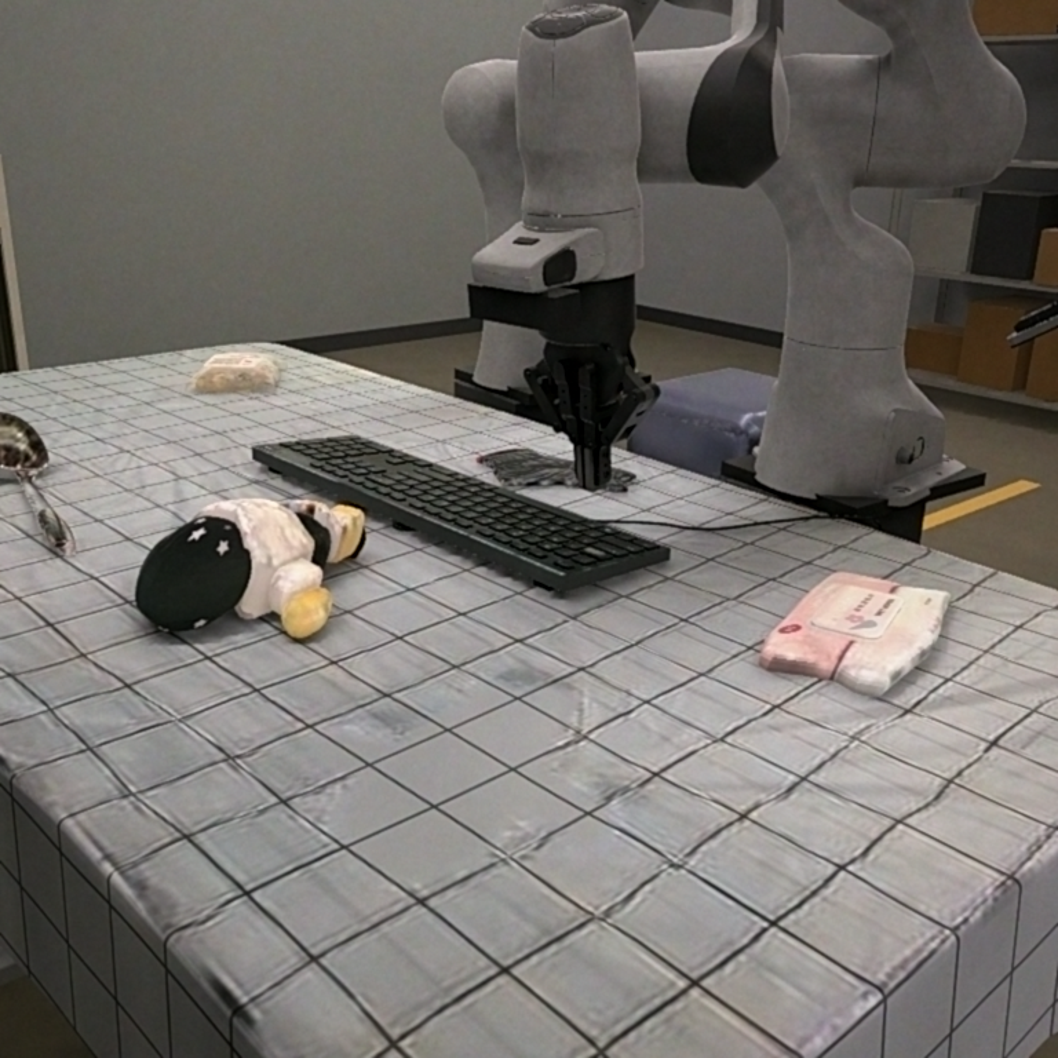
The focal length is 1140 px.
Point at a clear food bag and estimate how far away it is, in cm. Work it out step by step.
Position in the image: (218, 372)
Endpoints: (197, 373), (280, 373)
Apparent size = 280 - 197 = 83 px
Physical size ~ 10.4 cm
Depth = focal length * physical size / apparent size = 1140 * 10.4 / 83 = 142.8 cm
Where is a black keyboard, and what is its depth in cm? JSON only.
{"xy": [390, 480], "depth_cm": 105.1}
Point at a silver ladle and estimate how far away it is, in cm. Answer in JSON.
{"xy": [14, 449], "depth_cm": 111.2}
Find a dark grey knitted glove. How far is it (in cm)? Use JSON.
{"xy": [518, 467], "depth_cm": 113.7}
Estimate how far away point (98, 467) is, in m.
1.135
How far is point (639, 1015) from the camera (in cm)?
47.0
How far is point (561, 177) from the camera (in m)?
0.791
